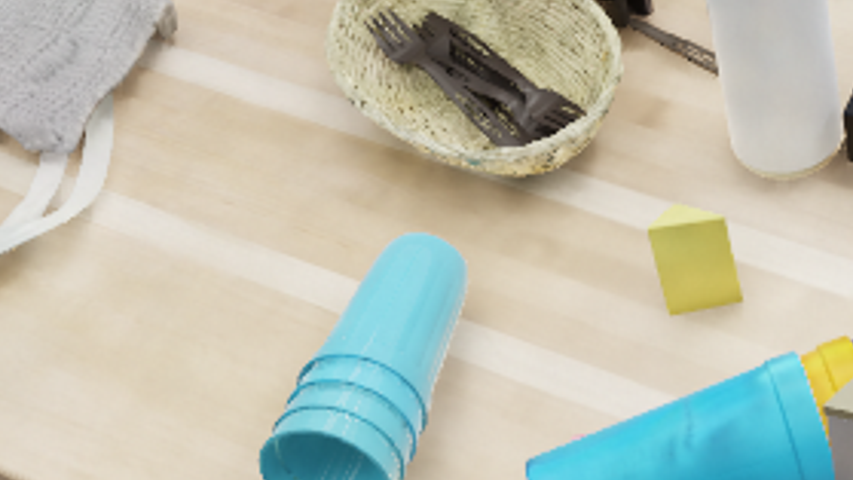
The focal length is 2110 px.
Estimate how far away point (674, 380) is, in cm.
119.7
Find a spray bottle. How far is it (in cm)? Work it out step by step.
Position in the image: (762, 38)
Opposite edges: (713, 34), (831, 18)
Span in the image = sqrt((831 - 713)^2 + (34 - 18)^2) = 119 px
Physical span ≈ 7.0 cm
Depth = focal length * physical span / span in the image = 2110 * 7.0 / 119 = 124.1 cm
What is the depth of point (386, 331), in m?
1.16
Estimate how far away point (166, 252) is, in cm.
132.7
